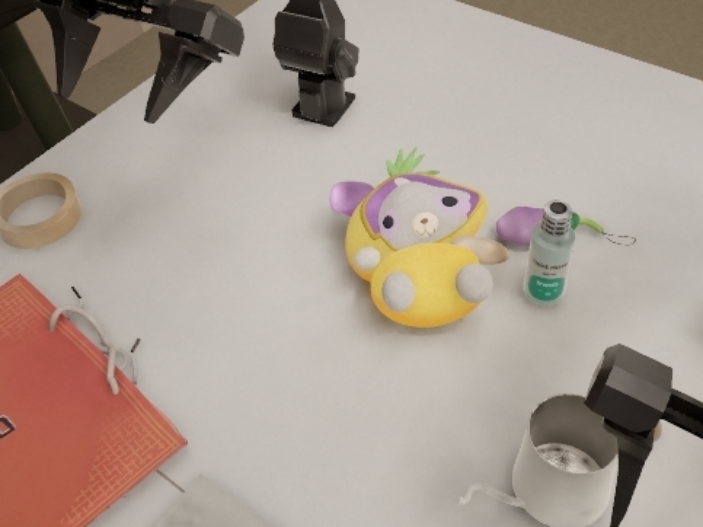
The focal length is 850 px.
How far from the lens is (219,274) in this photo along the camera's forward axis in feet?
3.037

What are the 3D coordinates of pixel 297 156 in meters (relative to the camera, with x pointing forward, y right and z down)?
(1.047, -0.067, -0.133)

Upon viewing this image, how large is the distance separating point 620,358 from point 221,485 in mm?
402

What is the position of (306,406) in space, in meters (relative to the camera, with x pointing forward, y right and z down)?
(0.809, -0.043, 0.136)

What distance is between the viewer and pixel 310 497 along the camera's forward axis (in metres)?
0.749

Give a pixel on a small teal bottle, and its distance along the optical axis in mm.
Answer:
[545, 252], 810 mm

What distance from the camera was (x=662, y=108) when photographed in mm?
1066

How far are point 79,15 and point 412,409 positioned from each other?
0.462 metres

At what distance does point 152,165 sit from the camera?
3.451ft

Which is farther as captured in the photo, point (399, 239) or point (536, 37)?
point (536, 37)

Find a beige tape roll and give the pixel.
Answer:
[57,227]

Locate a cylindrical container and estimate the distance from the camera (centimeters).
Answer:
(565, 441), 76.2 centimeters

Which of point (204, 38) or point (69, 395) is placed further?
point (69, 395)

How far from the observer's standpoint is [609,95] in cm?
108.9

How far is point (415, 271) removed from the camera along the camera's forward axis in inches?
32.12

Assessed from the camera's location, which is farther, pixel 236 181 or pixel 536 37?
pixel 536 37

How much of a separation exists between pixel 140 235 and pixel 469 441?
0.445 m

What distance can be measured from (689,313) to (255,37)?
713mm

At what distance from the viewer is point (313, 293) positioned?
2.954 ft

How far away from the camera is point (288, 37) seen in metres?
0.983
